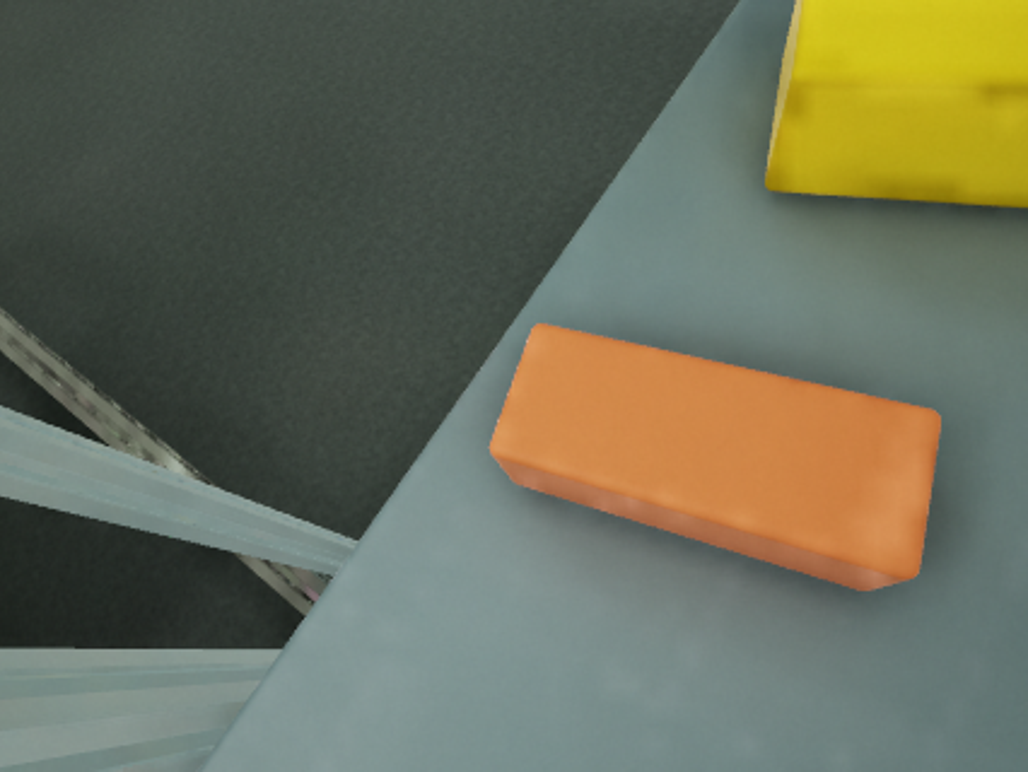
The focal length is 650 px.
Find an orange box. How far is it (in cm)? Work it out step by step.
Position in the image: (775, 483)
Edges: (502, 412), (928, 507)
Apparent size = √((928 − 502)² + (507 − 412)²) = 436 px
True size ≈ 9.8 cm
Distance from the camera = focal length × true size / apparent size = 650 × 9.8 / 436 = 14.6 cm
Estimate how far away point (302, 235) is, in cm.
111.9
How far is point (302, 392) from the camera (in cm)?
99.9
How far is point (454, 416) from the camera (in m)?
0.211
